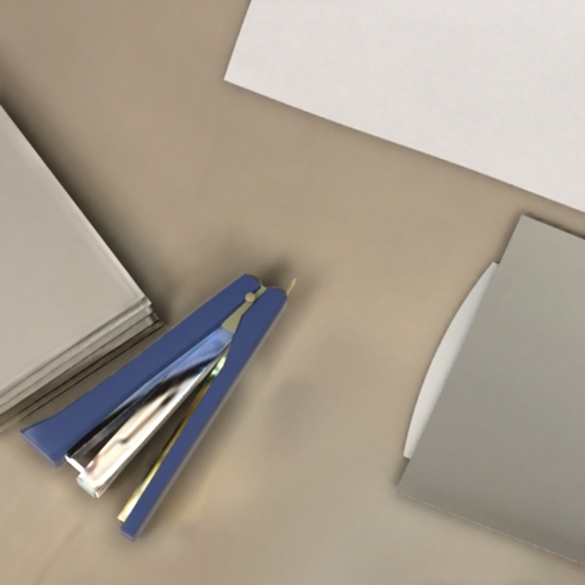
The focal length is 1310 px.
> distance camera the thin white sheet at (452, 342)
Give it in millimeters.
about 555mm
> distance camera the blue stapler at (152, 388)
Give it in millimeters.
about 537mm
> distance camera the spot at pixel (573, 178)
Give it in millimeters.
about 584mm
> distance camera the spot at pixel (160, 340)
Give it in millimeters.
about 527mm
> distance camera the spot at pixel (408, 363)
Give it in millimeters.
about 553mm
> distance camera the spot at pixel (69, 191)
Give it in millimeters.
about 568mm
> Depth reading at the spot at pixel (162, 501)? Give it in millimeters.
about 527mm
